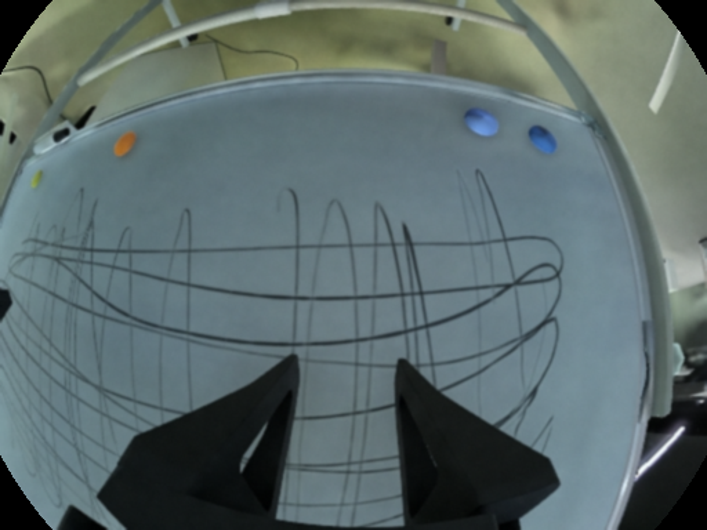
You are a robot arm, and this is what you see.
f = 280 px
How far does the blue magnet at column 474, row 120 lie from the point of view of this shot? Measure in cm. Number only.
17.3
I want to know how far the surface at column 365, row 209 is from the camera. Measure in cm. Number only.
16.1
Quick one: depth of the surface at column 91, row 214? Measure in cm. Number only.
17.0
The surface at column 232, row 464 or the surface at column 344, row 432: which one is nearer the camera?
surface at column 232, row 464
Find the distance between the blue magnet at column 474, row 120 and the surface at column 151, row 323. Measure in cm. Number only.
26.7
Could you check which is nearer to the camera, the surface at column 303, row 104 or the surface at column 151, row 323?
surface at column 151, row 323
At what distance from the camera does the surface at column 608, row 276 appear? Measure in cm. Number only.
14.6
